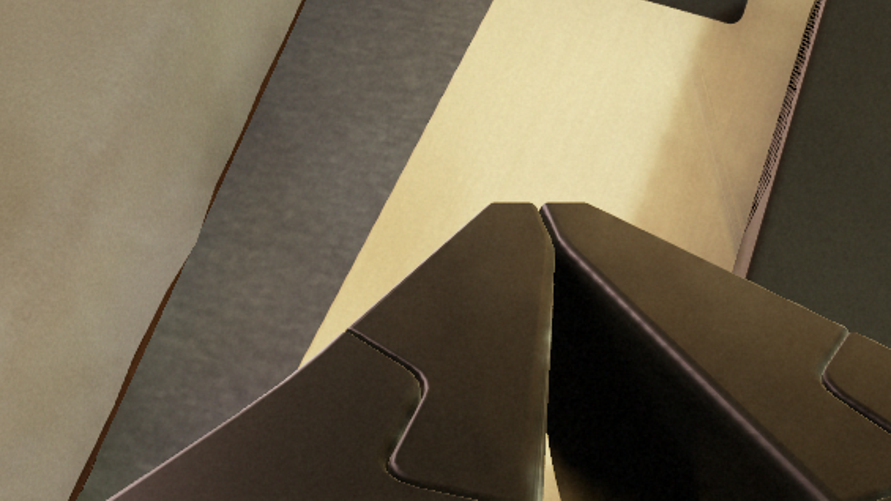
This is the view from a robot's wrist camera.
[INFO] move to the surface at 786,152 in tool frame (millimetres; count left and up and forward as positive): (-164, -125, 376)
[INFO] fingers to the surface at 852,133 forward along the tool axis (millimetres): 383
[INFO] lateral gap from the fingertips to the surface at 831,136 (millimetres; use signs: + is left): -188
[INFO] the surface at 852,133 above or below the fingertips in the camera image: above
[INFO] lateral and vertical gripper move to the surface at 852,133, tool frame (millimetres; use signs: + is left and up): (-199, -117)
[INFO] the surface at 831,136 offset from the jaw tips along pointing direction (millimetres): 382
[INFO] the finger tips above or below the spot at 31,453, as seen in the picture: above
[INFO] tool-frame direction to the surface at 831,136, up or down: down
